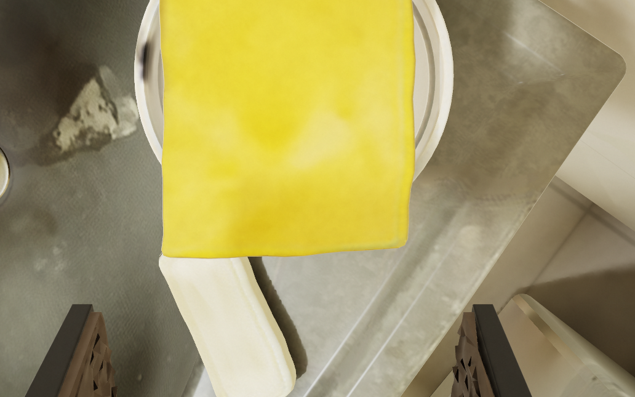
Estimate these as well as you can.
Camera-wise, pixel [602, 293] or pixel [100, 39], which is closer?
A) pixel [602, 293]
B) pixel [100, 39]
B
Find how much deeper the cream soap bar near [239, 314] is than pixel [328, 88] in this image.
A) 13.6 centimeters
B) 7.5 centimeters
A
From this vantage point, how far off is pixel [322, 117]?
A) 13.8 centimeters
B) 9.1 centimeters
C) 32.0 centimeters
D) 21.0 centimeters
D
What is the direct line distance between the cream soap bar near [239, 314] and pixel [285, 358]?
A) 5.7 centimeters
B) 21.1 centimeters
C) 11.0 centimeters
D) 3.0 centimeters
D
From this vantage point, how far off is pixel [406, 41]?
A) 33.9 centimeters
B) 20.7 centimeters
B
Could you check which is nearer to the camera, pixel [285, 358] or pixel [601, 244]?
A) pixel [285, 358]
B) pixel [601, 244]
A
Say how far pixel [602, 293] is from pixel [601, 244].
A) 2.5 centimeters
B) 4.4 centimeters
C) 1.4 centimeters
D) 7.7 centimeters
D
